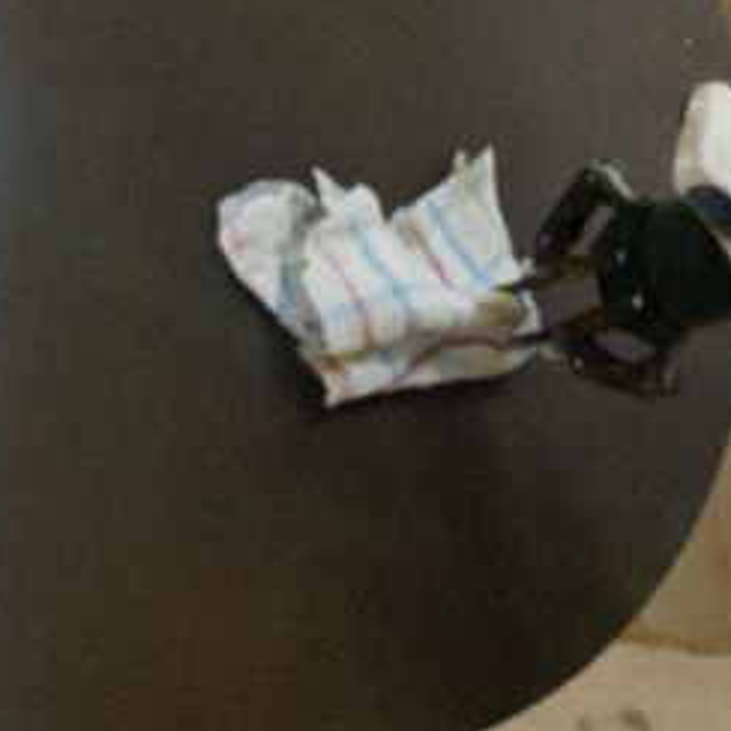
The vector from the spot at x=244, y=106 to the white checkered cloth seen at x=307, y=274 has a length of 0.4 feet.
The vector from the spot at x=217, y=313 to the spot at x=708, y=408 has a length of 1.3 feet.
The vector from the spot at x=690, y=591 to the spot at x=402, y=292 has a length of 4.5 feet.
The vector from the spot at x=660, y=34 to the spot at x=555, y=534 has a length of 1.4 feet.
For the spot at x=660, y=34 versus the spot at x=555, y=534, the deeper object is the spot at x=660, y=34.
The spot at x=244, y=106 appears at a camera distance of 4.7 feet.
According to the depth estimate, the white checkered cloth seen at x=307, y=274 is 4.5 feet from the camera.
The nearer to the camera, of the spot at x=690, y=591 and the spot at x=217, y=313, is the spot at x=217, y=313.
